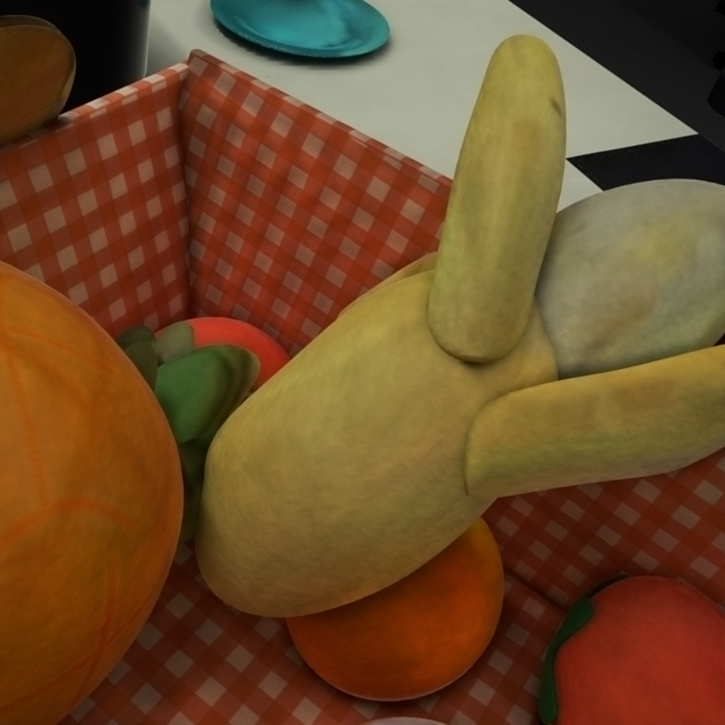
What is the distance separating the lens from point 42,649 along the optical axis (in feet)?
0.341

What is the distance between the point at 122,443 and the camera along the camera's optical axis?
11.6 cm

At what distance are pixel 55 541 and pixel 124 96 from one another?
140 mm

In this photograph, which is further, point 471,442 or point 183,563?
point 183,563

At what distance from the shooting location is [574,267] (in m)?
0.144

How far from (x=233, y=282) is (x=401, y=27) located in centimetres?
33.5

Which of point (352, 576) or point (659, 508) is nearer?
point (352, 576)

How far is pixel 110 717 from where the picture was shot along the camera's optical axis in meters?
0.189

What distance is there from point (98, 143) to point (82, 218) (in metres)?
0.019

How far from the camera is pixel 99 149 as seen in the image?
0.204 meters

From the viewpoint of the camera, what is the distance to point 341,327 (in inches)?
6.02

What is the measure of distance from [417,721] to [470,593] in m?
0.033

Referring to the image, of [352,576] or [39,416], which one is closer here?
[39,416]

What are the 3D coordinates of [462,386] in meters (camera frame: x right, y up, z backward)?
(0.017, -0.004, -0.139)

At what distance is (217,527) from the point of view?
161mm

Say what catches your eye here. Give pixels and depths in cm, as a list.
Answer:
- yellow peeled banana (610, 283): 14.2 cm

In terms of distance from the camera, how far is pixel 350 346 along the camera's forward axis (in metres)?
0.148

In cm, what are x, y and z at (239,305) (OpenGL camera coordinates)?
(-3.6, 1.7, -24.2)
